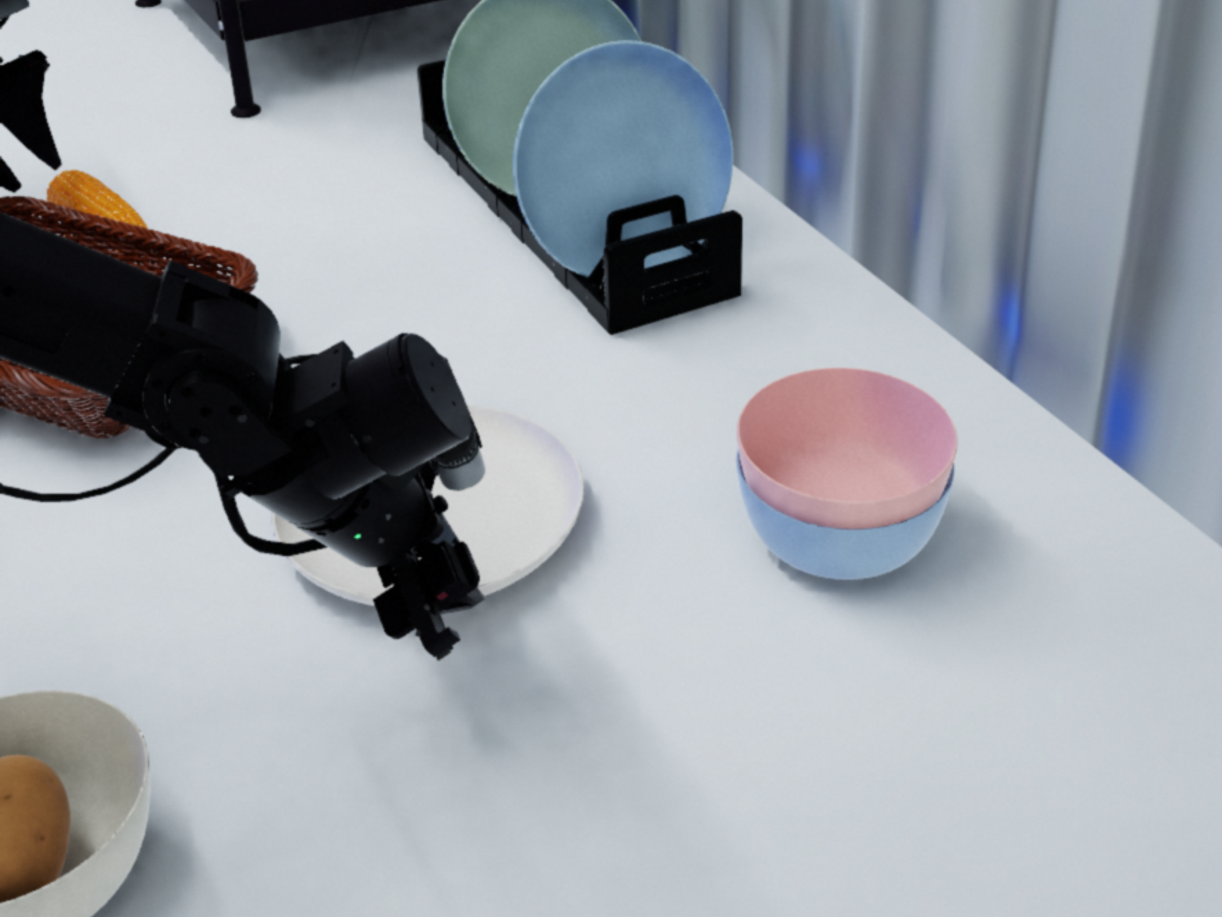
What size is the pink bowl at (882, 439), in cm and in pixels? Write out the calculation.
True size ≈ 14.1 cm
Edges: (738, 448), (956, 448)
Size in the image = 956 - 738 = 218 px
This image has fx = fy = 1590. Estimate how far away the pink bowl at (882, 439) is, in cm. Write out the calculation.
Depth = focal length * true size / size in the image = 1590 * 14.1 / 218 = 102.8 cm
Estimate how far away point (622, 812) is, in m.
0.865
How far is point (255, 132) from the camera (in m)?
1.595
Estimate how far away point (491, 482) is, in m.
1.106
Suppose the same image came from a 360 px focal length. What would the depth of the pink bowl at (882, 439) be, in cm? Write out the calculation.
Depth = focal length * true size / size in the image = 360 * 14.1 / 218 = 23.3 cm
